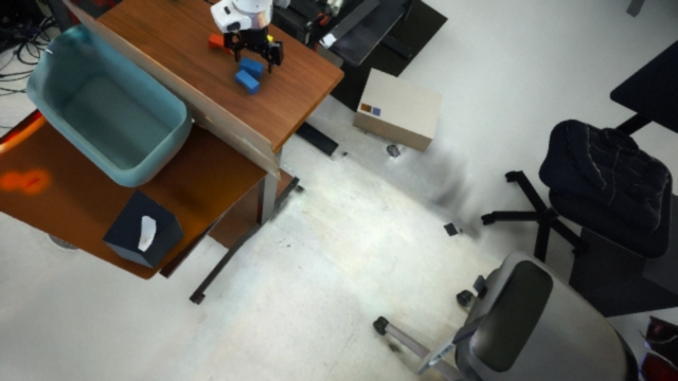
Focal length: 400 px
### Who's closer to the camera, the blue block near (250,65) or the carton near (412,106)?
the blue block

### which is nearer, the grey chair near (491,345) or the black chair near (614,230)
the grey chair

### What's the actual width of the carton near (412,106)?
about 38.2 cm

